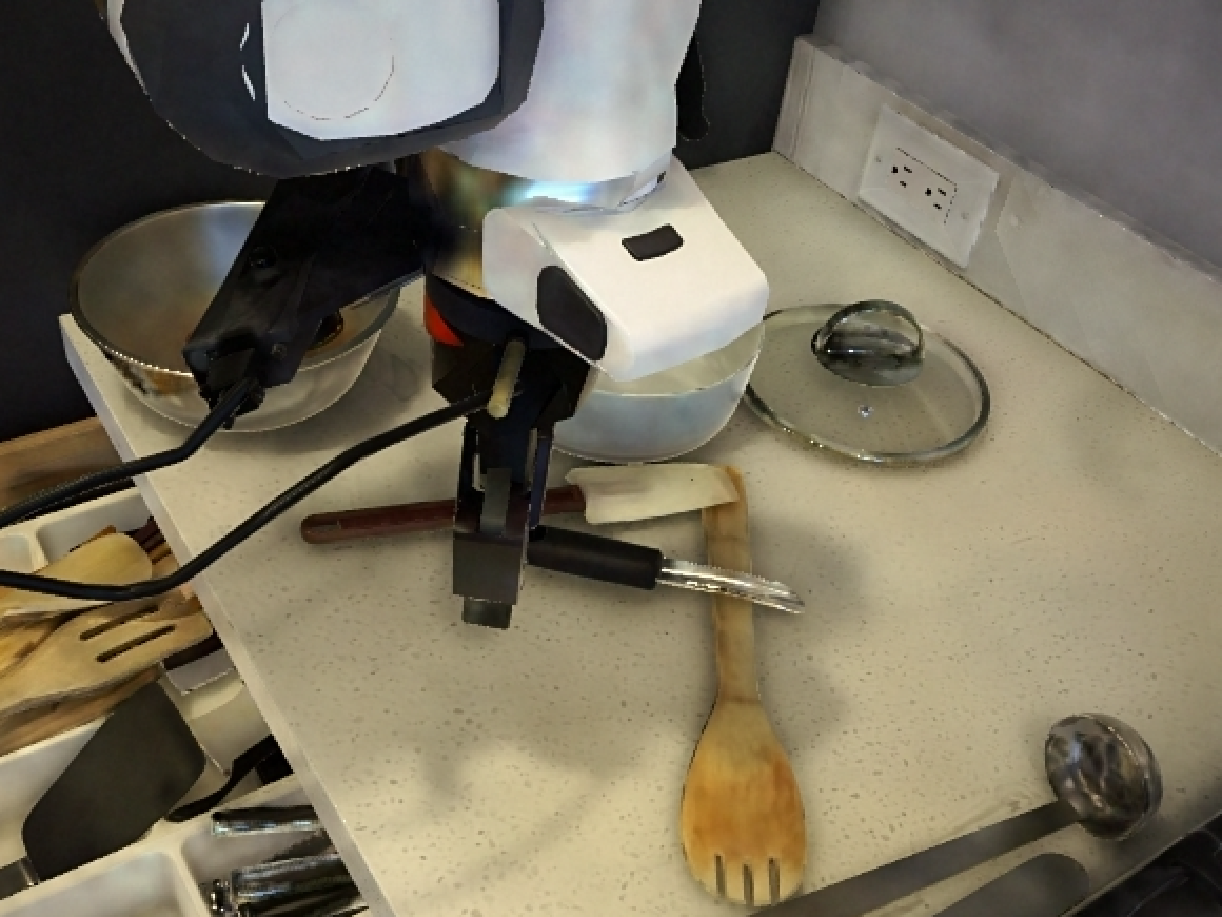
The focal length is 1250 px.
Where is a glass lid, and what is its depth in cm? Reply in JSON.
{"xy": [915, 407], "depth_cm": 81.4}
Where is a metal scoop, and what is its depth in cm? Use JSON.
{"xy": [1119, 791], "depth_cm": 60.7}
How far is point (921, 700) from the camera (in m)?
0.658
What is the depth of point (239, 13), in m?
0.303
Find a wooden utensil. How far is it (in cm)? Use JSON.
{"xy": [734, 764], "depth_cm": 60.6}
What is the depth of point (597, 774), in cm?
60.7
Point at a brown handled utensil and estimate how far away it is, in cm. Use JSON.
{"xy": [671, 485], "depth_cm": 75.3}
